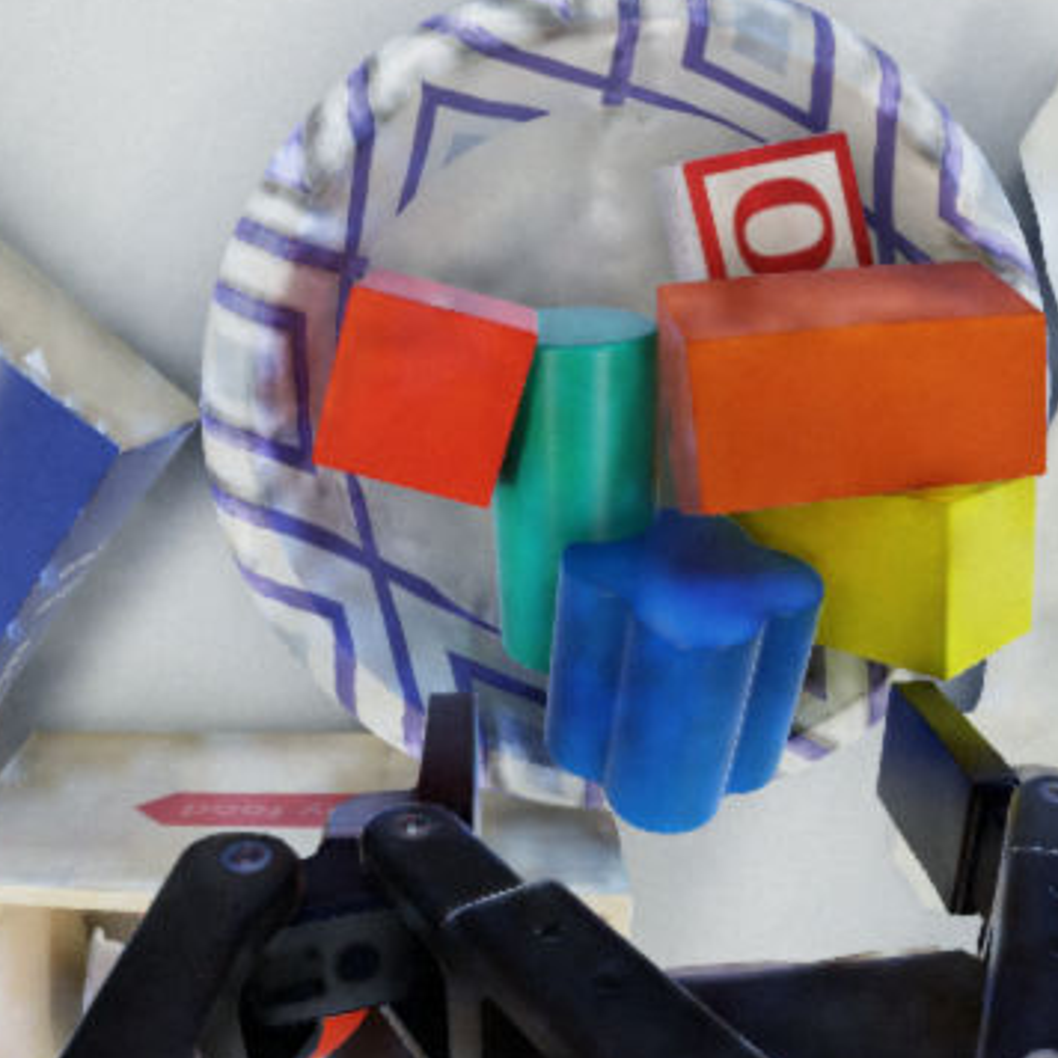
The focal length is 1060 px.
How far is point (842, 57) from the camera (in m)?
0.152
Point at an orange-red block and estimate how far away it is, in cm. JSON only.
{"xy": [943, 417], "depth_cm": 15.3}
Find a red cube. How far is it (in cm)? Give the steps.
Location: (423, 420)
Endpoints: (333, 362), (516, 410)
Apparent span = sqrt((516 - 333)^2 + (410 - 362)^2) = 189 px
Actual span ≈ 2.9 cm
Depth = focal length * actual span / apparent span = 1060 * 2.9 / 189 = 16.3 cm
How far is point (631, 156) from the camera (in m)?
0.189
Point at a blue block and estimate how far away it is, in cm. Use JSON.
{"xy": [667, 616], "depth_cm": 15.9}
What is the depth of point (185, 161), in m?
0.189
